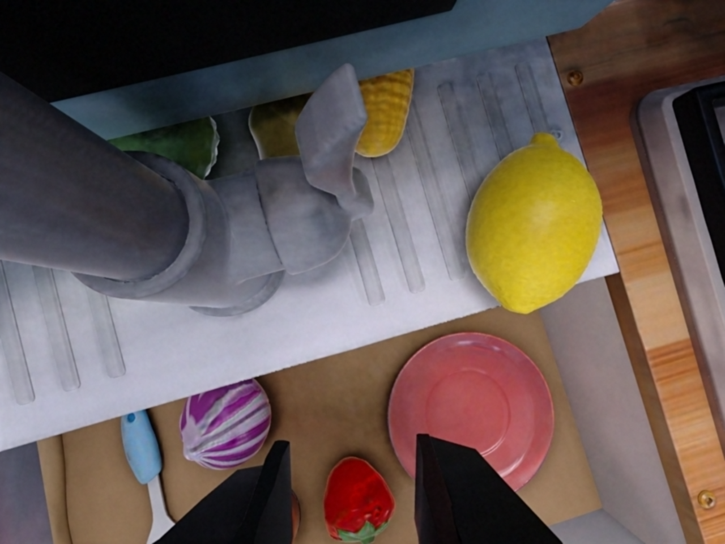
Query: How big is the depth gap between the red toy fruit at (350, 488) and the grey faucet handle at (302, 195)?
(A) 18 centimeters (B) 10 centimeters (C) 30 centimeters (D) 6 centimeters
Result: (B) 10 centimeters
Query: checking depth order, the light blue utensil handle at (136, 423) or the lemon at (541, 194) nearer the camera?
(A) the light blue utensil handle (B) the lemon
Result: (B) the lemon
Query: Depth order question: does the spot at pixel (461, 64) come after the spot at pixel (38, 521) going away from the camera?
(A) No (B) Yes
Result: (A) No
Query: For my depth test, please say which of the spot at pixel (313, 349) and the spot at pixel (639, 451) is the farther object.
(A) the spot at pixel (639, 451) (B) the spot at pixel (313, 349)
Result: (A) the spot at pixel (639, 451)
